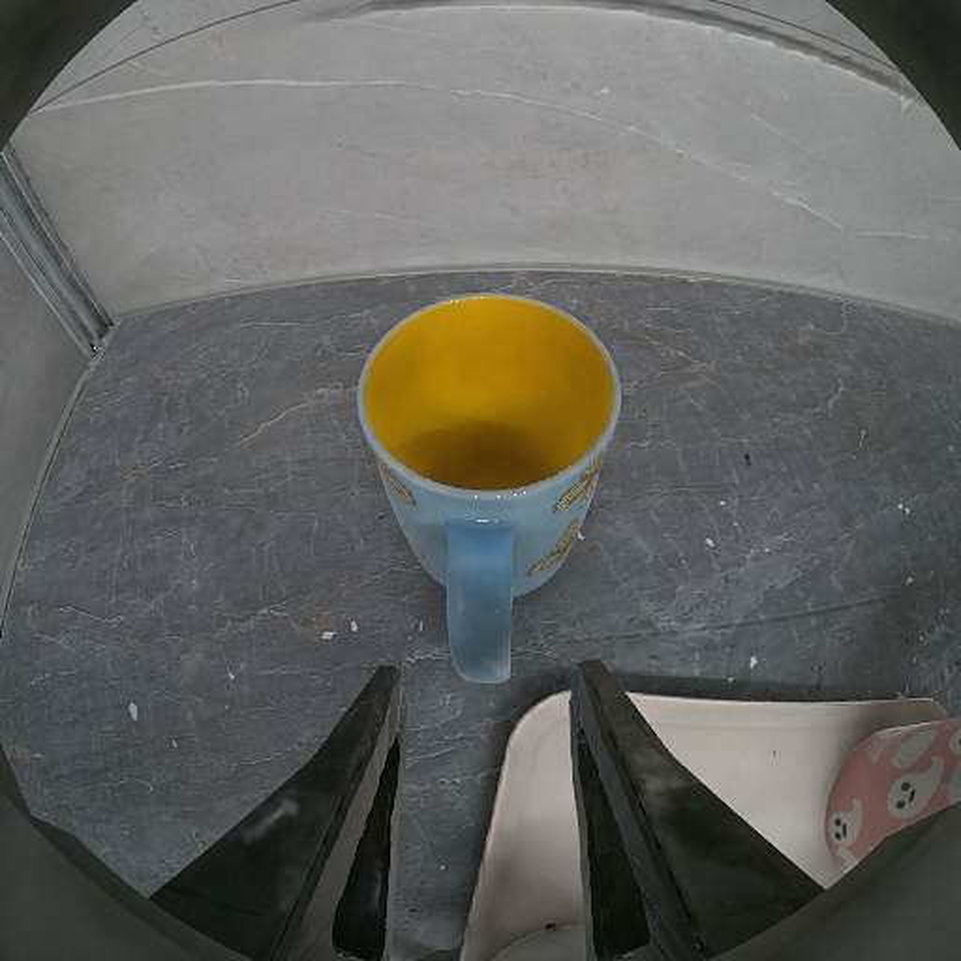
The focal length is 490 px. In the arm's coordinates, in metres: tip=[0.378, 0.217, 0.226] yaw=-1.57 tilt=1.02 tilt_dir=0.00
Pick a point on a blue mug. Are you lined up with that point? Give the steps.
Blue mug: pixel (496, 381)
Spot straight below the gripper: (491, 709)
Error right in the image ≈ 0.006 m
Error up in the image ≈ 0.134 m
Image right, in the arm's axes = (cos(yaw), sin(yaw)) = (cos(-1.57), sin(-1.57)) = (0.001, -1.000)
Image up, in the arm's axes = (-sin(yaw), cos(yaw)) = (1.000, 0.001)
Move = error right × image right + error up × image up = 0.006 × (0.001, -1.000) + 0.134 × (1.000, 0.001) = (0.134, -0.006) m
Target = tip + move = (0.378, 0.217) + (0.134, -0.006) = (0.512, 0.211) m
Length of the move = √(0.134² + (-0.006)²) = 0.134 m
Lined up (within 0.02 m)? 0.134 ≥ 0.02, so no
